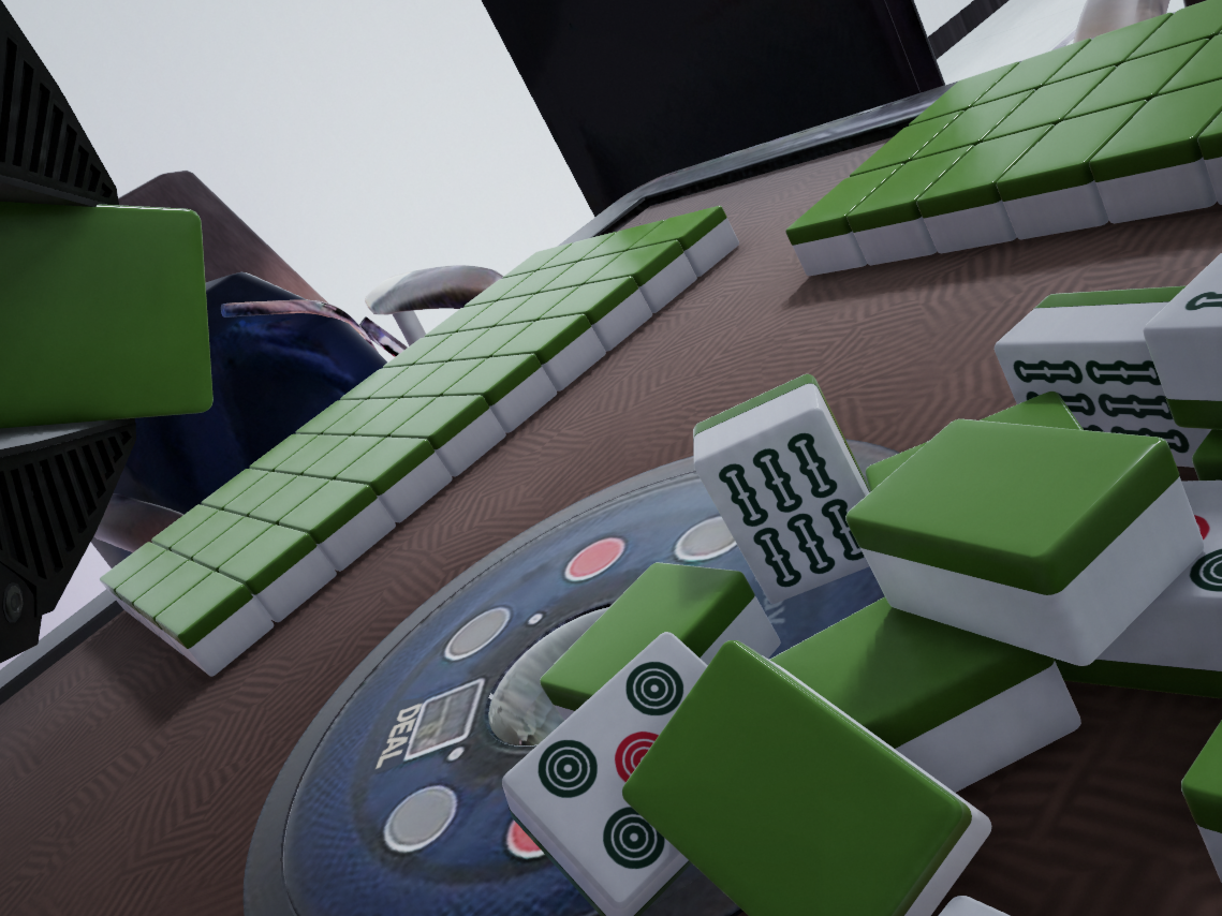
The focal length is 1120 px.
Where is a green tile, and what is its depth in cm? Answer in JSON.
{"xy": [1006, 549], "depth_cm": 19.1}
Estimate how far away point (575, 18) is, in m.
1.355
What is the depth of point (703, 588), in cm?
28.4
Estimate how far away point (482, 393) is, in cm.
55.2
